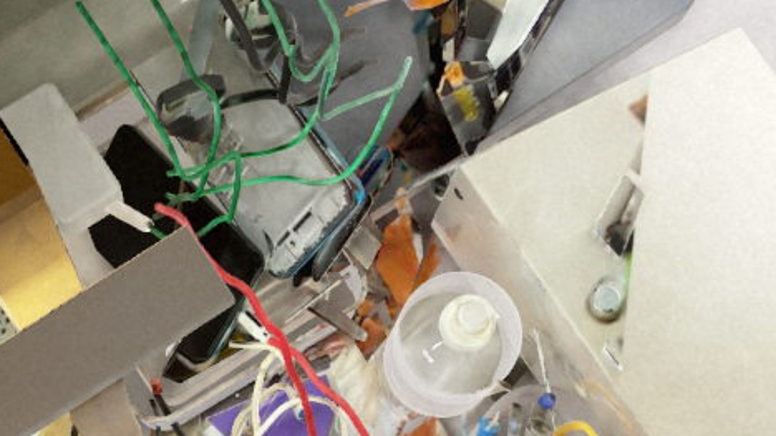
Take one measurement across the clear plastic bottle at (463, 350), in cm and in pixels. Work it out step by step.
Actual size ~ 6.5 cm
Opposite edges: (398, 318), (508, 373)
Size in pixels = sqrt((508 - 398)**2 + (373 - 318)**2) = 123 px
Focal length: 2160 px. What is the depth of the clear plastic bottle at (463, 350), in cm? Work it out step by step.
Distance = focal length * actual size / size in pixels = 2160 * 6.5 / 123 = 114.1 cm
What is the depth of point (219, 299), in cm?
69.0
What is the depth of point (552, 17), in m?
1.279
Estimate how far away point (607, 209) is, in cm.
113.4
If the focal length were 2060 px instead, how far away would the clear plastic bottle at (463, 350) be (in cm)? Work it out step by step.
Distance = focal length * actual size / size in pixels = 2060 * 6.5 / 123 = 108.9 cm
